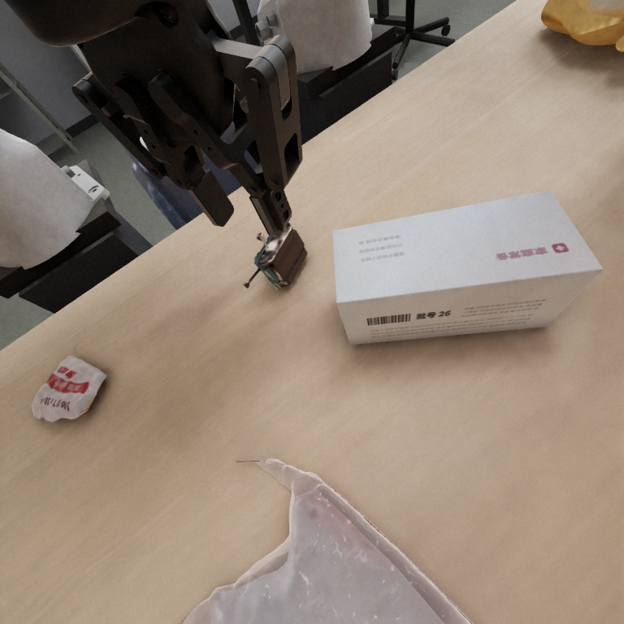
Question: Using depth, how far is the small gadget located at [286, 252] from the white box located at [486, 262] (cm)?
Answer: My estimate is 14.8cm.

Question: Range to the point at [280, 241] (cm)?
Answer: Somewhere near 23.4cm.

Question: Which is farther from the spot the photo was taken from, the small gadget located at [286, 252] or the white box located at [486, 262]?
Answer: The small gadget sits farther back.

